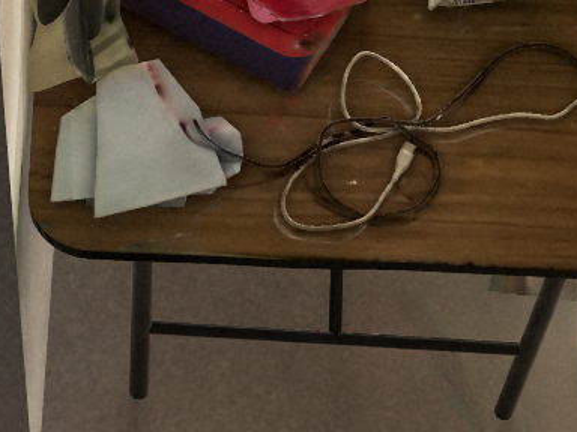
The vector from the dark cable at <388, 215> to the white usb cable at <404, 159> has a length of 6 cm.
The real-world distance between the white papers at <151, 116> and the surface at <262, 255> is approximately 16 cm.
Looking through the camera, the white usb cable at <404, 159> is about 230 cm away.
